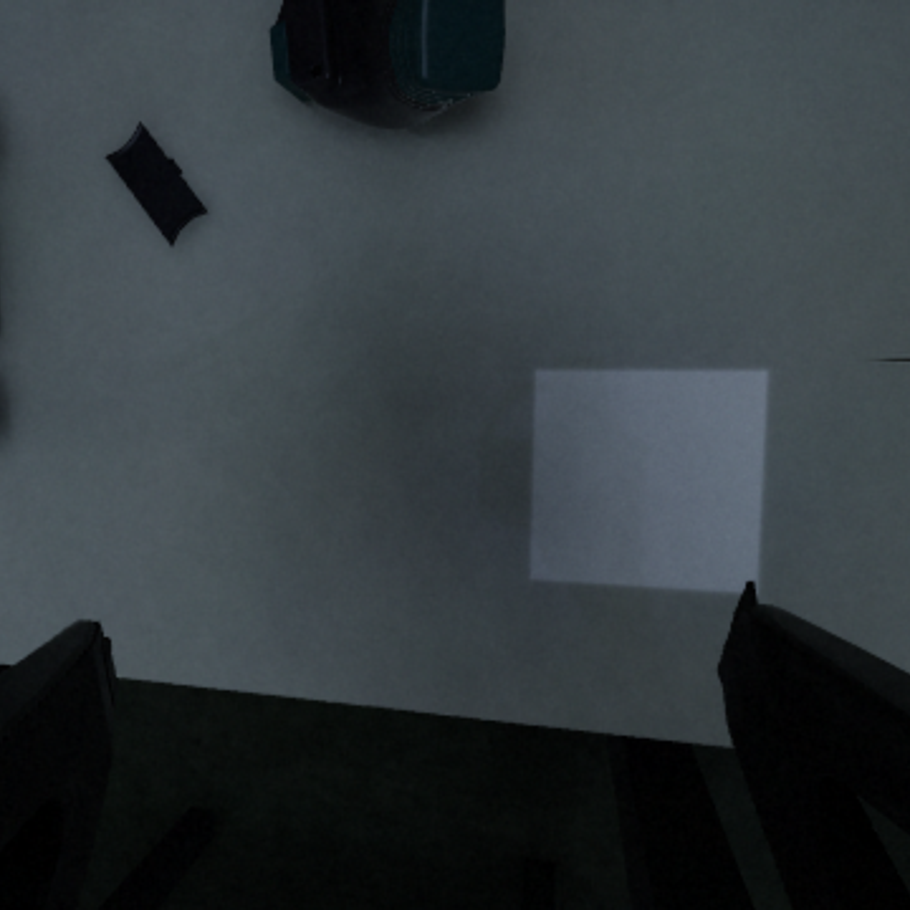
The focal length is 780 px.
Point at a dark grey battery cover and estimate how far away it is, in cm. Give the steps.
Pixel: (135, 165)
Edges: (126, 141), (186, 222)
Apparent size = sqrt((186 - 126)^2 + (222 - 141)^2) = 101 px
Actual size: about 4.5 cm
Depth = focal length * actual size / apparent size = 780 * 4.5 / 101 = 34.8 cm
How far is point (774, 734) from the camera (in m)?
0.08
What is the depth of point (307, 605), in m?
0.33
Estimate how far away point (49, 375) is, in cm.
35.5
